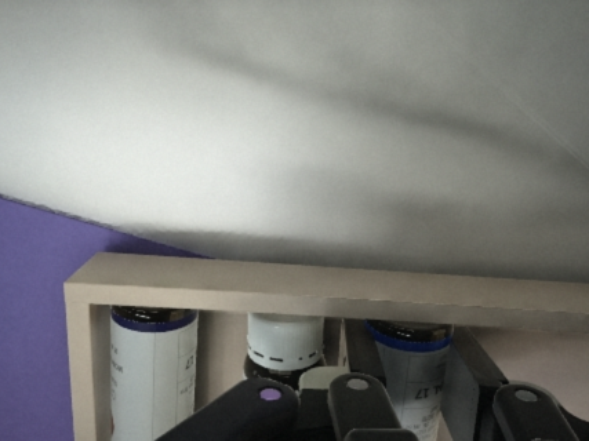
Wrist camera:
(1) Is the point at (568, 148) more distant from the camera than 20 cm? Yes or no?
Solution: No.
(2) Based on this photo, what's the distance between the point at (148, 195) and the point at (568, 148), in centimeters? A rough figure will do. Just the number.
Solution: 12
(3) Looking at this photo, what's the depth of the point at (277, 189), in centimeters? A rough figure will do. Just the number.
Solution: 17
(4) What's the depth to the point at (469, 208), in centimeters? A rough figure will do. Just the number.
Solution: 17
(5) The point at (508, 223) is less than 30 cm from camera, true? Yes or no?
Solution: Yes.
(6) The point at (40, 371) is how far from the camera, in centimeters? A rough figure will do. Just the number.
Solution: 19
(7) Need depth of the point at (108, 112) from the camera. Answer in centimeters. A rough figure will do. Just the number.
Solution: 17
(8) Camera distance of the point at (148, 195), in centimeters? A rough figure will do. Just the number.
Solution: 17
